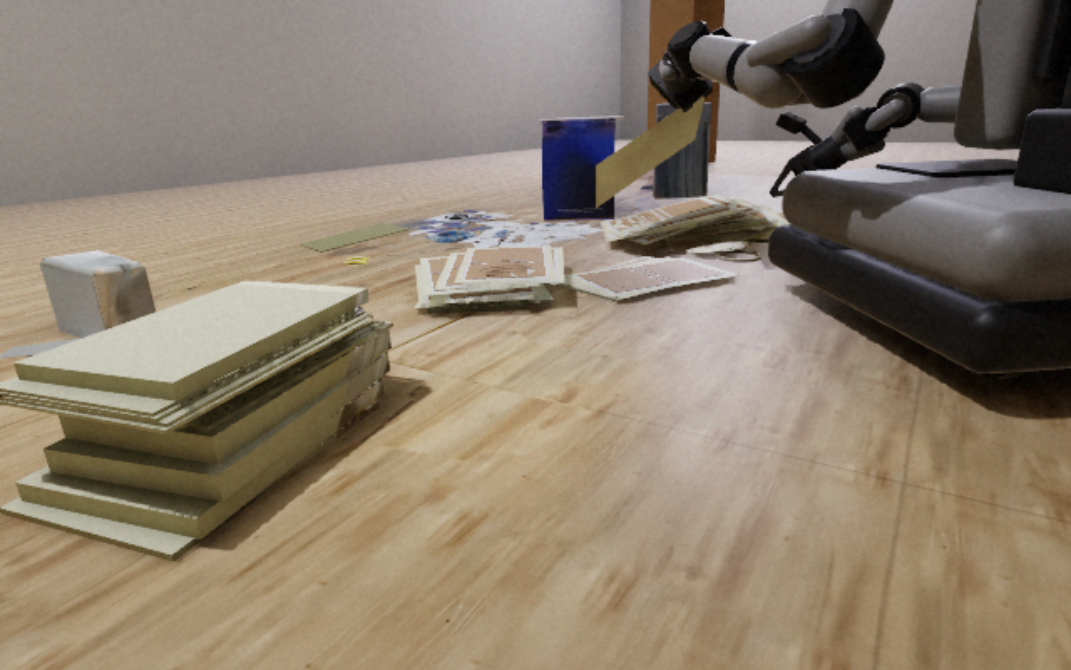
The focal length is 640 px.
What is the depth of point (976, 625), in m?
0.385
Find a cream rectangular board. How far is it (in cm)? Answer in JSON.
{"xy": [139, 355], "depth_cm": 52.7}
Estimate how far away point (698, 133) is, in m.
2.035
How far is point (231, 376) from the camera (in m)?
0.525
